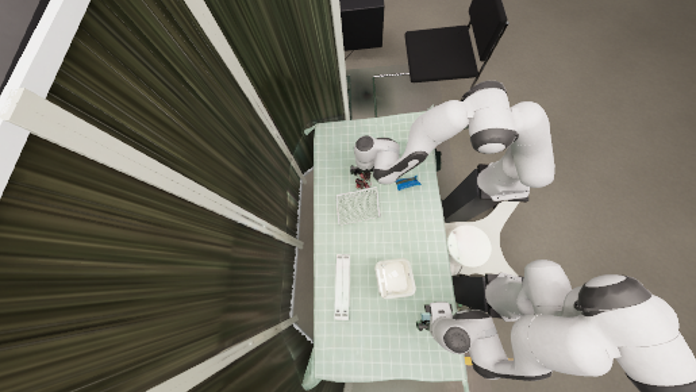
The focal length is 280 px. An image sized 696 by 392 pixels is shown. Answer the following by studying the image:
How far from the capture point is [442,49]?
1859 mm

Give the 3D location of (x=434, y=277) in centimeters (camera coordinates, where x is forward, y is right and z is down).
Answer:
(126.4, 37.3, 35.2)

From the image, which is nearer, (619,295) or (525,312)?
(619,295)

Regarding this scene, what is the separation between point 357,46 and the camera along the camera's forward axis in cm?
245.8

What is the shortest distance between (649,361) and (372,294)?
33.68 inches

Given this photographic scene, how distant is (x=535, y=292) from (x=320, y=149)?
106.5 centimetres

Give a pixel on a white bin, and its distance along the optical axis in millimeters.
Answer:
[387, 272], 1279 millimeters

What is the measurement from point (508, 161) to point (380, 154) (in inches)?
19.81

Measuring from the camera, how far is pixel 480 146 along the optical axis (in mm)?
789

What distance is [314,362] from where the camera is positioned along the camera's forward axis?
1.21m

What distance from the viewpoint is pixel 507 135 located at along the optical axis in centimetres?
75.8

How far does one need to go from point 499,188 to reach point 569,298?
56.2 centimetres

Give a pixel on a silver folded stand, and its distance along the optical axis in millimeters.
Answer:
(343, 272), 1279 millimeters

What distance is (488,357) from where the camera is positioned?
847 mm

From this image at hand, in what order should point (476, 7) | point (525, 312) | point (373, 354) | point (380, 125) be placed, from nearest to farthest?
point (525, 312) → point (373, 354) → point (380, 125) → point (476, 7)

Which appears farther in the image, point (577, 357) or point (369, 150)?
point (369, 150)

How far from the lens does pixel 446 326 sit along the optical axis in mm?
863

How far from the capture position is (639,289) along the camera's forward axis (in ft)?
1.81

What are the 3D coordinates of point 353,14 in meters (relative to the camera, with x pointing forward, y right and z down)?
(2.133, 0.036, -1.461)
